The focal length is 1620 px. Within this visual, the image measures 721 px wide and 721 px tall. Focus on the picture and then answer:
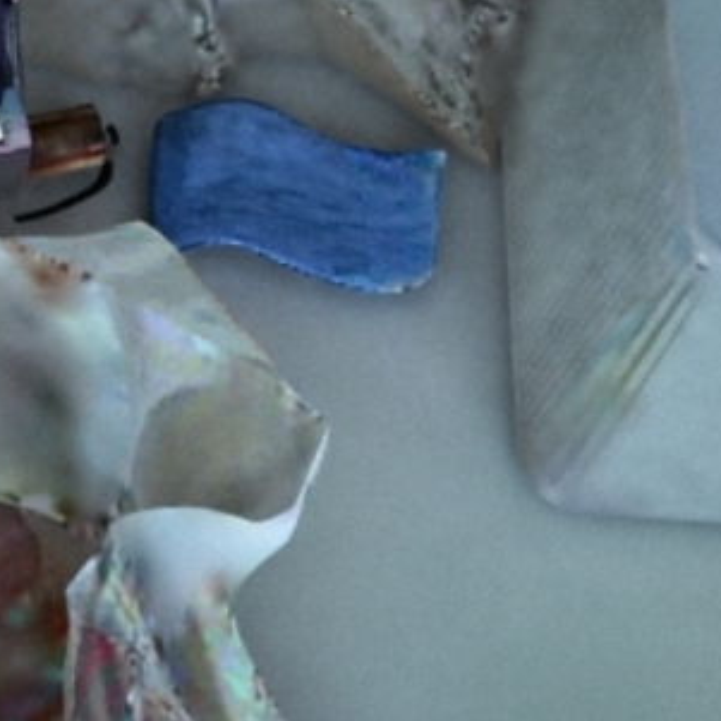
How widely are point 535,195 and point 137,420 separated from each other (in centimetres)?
19.3

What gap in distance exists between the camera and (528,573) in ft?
1.972

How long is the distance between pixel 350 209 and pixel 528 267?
2.89 inches

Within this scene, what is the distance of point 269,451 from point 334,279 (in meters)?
0.138

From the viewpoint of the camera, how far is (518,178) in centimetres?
66.1

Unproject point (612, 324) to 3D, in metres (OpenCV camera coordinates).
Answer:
(0.084, -0.012, 0.541)

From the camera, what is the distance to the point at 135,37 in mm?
661

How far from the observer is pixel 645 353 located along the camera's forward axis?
530 mm

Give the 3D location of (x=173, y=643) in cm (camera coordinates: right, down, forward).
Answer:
(-5.7, 8.6, 49.1)

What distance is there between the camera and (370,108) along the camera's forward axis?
68.8cm

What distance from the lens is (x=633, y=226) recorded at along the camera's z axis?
53.2 centimetres

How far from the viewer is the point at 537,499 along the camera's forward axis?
0.616 meters

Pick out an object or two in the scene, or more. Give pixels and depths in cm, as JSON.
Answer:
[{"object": "blue kitchen sponge", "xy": [235, 147], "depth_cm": 63.6}, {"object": "small bronze torch", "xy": [82, 135], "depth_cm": 62.7}]

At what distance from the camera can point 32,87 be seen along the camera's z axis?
2.174ft
